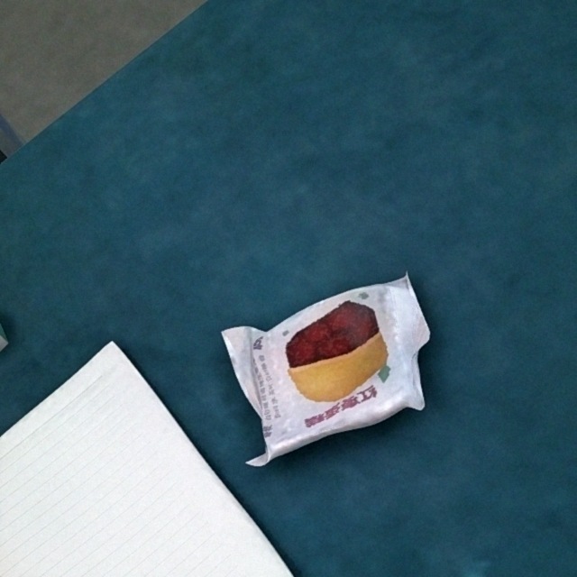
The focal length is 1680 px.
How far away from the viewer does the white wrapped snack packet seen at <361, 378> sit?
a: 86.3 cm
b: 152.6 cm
a
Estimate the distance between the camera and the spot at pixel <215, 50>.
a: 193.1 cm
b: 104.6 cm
b
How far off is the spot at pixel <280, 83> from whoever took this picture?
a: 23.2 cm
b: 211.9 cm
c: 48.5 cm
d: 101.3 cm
d
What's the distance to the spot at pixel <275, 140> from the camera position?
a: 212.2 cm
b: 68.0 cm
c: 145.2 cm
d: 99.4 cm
d
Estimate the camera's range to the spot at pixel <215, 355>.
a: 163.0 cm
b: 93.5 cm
b
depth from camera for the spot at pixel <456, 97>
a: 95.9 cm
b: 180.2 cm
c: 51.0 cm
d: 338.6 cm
a
